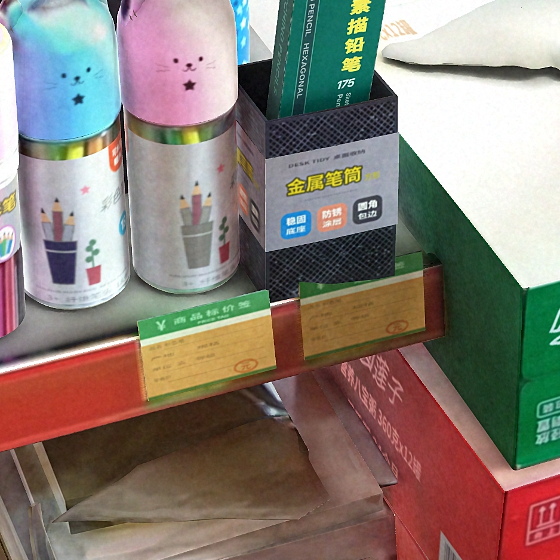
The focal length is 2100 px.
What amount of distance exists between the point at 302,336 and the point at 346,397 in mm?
184

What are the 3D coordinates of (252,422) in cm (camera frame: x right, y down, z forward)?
(-1.6, 8.0, 118.4)

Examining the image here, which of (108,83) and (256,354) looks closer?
(108,83)

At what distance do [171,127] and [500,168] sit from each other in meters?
0.181

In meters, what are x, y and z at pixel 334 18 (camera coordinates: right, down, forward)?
(0.026, -0.125, 1.005)

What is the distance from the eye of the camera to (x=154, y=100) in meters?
1.018

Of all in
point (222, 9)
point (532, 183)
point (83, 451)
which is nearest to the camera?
point (222, 9)

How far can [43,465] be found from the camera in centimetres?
119.7

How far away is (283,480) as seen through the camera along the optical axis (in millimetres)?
1154

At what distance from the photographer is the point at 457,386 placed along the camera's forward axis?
1.142 m

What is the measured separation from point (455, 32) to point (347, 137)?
158 mm

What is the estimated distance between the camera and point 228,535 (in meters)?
1.167

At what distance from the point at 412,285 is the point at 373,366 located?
0.393ft

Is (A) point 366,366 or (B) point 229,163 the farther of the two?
(A) point 366,366

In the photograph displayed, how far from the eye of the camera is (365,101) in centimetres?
105.8

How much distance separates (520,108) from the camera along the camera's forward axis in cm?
113.7

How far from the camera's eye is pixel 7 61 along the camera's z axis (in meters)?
0.969
